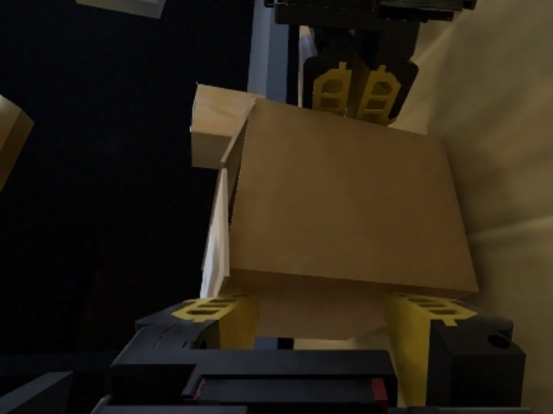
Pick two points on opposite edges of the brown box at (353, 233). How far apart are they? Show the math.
Physical size ≈ 13.0 cm
Edges: (212, 208), (470, 254)
Size in pixels = √((470 − 212)² + (254 − 208)²) = 262 px
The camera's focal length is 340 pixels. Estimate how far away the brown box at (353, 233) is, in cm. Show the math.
Distance = focal length × physical size ÷ size in pixels = 340 × 13.0 ÷ 262 = 16.9 cm
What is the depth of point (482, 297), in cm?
17.2
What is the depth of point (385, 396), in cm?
7.3
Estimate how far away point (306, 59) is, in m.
0.17
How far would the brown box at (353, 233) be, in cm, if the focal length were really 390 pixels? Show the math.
Distance = focal length × physical size ÷ size in pixels = 390 × 13.0 ÷ 262 = 19.4 cm
